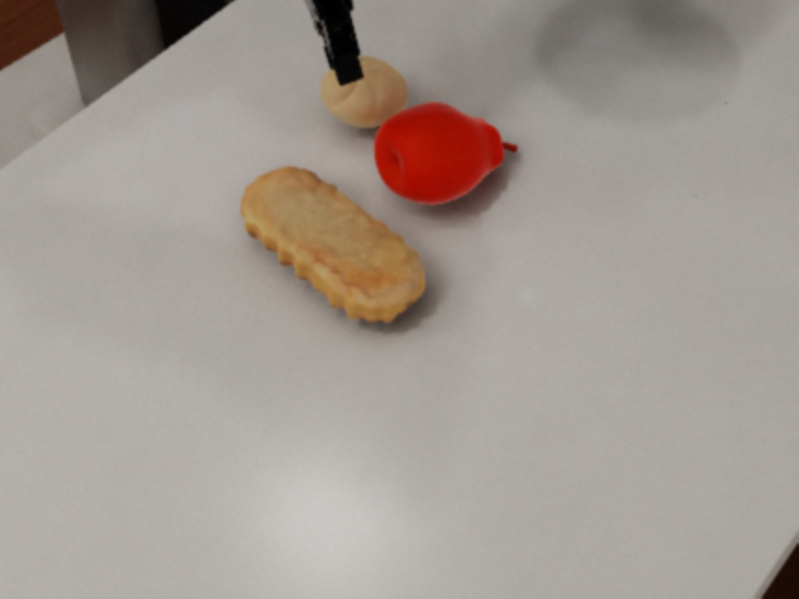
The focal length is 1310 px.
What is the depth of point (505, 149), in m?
0.960
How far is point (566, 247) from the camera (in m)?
0.904
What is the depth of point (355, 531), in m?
0.761
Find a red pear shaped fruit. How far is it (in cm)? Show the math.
Pixel: (427, 160)
Endpoints: (389, 188), (473, 116)
Apparent size = sqrt((473 - 389)^2 + (188 - 116)^2) = 111 px
Physical size: about 8.1 cm
Distance = focal length * physical size / apparent size = 1310 * 8.1 / 111 = 95.6 cm
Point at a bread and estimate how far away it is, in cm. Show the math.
Pixel: (319, 219)
Endpoints: (301, 279), (360, 208)
Apparent size = sqrt((360 - 301)^2 + (279 - 208)^2) = 92 px
Physical size: about 6.4 cm
Distance = focal length * physical size / apparent size = 1310 * 6.4 / 92 = 91.1 cm
